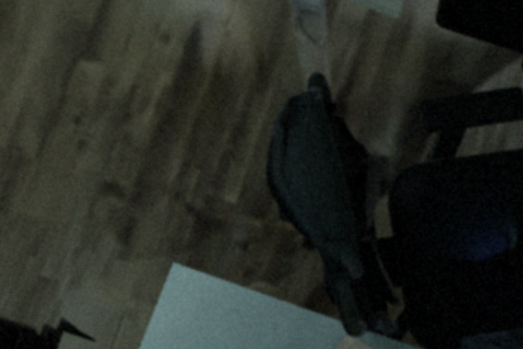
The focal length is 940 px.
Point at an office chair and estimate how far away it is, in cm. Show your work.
Pixel: (462, 224)
Endpoints: (423, 347), (442, 98)
Size in pixels = √((442 - 423)² + (347 - 98)²) = 250 px
Physical size ≈ 59.9 cm
Distance from the camera = focal length · physical size / size in pixels = 940 · 59.9 / 250 = 225.2 cm
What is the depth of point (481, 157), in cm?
238.1
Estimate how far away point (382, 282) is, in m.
1.978
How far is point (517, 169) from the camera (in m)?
2.373
